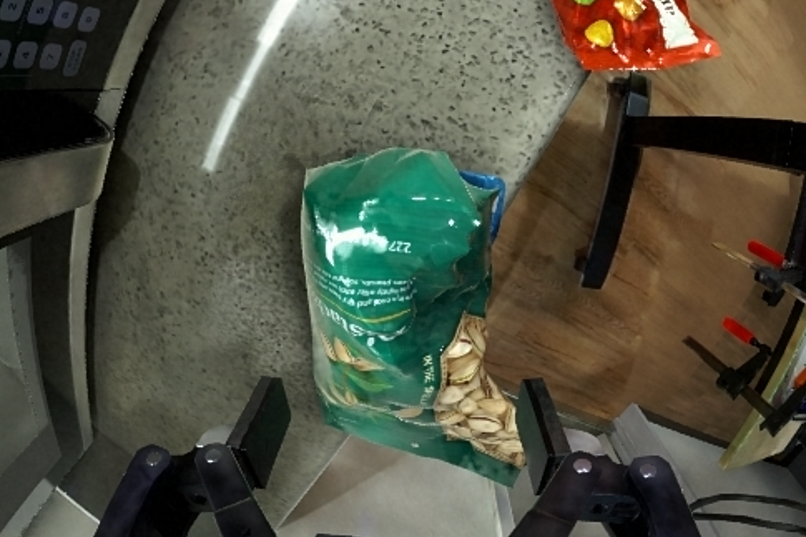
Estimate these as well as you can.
How far forward is the green sachet located at (378, 371), measured from the fingertips along where the gripper points, in inches?
Answer:
0.9 inches
Left of the end effector or right of it, where's the green sachet located at (378, 371)?
Answer:
left
Would the spot at (137, 9) remain out ahead of the end effector after it moves 0.8 inches forward? (yes/no)
Answer:
yes
If the end effector should aim straight at the spot at (137, 9), what in-plane move is needed, in inches?
Answer:
5.3 inches to the left, then 6.6 inches up
Find the gripper displacement, left-right and up-down in the camera view, that aligns it with the spot at (398, 235). In inches, please.
Answer:
0.0 inches to the left, then 2.2 inches up
